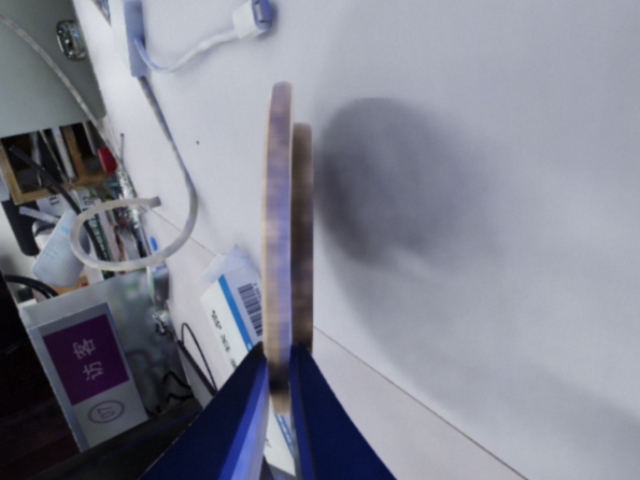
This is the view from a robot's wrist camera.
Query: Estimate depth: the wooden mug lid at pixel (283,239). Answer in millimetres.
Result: Roughly 101 millimeters from the viewpoint.
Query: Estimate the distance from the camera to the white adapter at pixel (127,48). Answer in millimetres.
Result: Maybe 327 millimeters.
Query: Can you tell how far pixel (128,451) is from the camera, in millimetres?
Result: Estimated at 574 millimeters.
